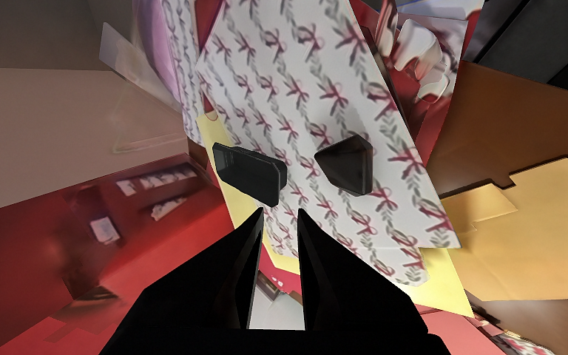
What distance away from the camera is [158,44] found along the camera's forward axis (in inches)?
25.58

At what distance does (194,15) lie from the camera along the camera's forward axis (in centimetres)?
18.9

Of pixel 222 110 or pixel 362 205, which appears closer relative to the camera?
pixel 362 205

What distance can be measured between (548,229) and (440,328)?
175 mm

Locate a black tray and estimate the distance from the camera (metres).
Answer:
[232, 163], 0.235 metres

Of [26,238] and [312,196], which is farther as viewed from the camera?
[26,238]

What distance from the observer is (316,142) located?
0.15 m

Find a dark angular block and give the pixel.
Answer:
(348, 154)

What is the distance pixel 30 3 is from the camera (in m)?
0.95

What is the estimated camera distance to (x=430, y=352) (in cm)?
3.3

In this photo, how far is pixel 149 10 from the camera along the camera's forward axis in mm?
652

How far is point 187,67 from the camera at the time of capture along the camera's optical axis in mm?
308

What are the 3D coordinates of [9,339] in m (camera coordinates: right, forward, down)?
(-0.289, 0.180, 0.171)

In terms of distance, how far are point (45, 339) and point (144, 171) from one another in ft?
0.90

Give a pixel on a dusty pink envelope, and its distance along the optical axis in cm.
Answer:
(490,328), 19.3 cm

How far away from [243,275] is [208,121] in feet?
0.74

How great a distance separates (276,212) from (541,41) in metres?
0.72

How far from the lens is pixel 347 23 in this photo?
11.0cm

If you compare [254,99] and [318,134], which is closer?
[318,134]

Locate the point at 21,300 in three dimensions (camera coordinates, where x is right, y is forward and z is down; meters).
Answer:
(-0.310, 0.202, 0.145)
